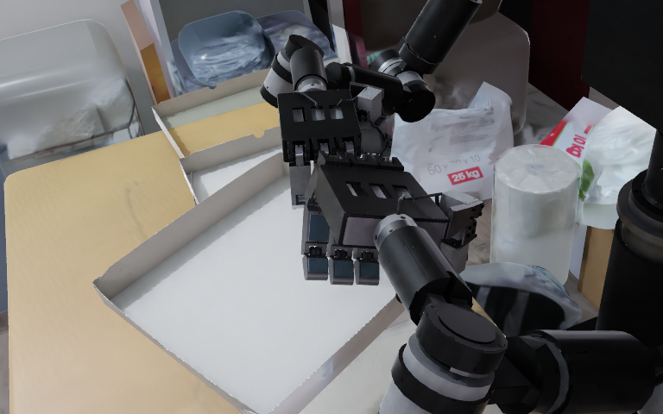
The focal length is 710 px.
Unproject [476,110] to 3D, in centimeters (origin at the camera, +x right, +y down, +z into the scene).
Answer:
(50.2, -33.4, 245.4)

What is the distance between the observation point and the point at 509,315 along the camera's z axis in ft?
5.65

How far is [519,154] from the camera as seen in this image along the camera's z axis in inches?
83.52

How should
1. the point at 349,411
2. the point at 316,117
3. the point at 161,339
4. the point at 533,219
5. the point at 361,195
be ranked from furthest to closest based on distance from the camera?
1. the point at 533,219
2. the point at 349,411
3. the point at 316,117
4. the point at 161,339
5. the point at 361,195

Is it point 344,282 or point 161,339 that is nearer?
point 344,282

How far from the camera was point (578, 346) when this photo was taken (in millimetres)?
560

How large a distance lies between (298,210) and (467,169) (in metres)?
1.62

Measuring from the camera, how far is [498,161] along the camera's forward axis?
6.905ft

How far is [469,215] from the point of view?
0.67 m

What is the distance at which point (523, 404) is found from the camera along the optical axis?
1.779 ft

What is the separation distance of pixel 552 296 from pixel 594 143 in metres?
0.45

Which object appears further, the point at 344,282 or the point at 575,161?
the point at 575,161

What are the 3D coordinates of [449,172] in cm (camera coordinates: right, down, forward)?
(42.3, -12.3, 254.0)

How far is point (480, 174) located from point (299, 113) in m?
1.71

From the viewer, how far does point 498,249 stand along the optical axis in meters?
2.20

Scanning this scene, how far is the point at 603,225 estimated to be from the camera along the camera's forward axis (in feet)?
6.12

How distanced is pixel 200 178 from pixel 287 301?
0.57m

